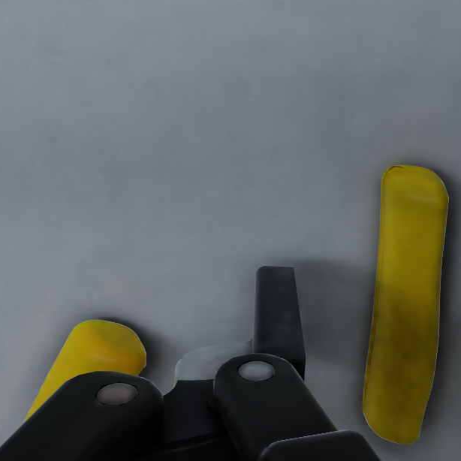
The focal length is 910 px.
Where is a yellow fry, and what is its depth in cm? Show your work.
Position in the image: (402, 240)
Edge pixels: (394, 442), (418, 166)
Size in pixels = √((418 - 394)² + (442 - 166)²) = 277 px
Physical size ≈ 5.5 cm
Depth = focal length · physical size / size in pixels = 910 · 5.5 / 277 = 18.1 cm
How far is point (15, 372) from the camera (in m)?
0.183
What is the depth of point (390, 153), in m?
0.168
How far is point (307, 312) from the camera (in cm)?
17.9
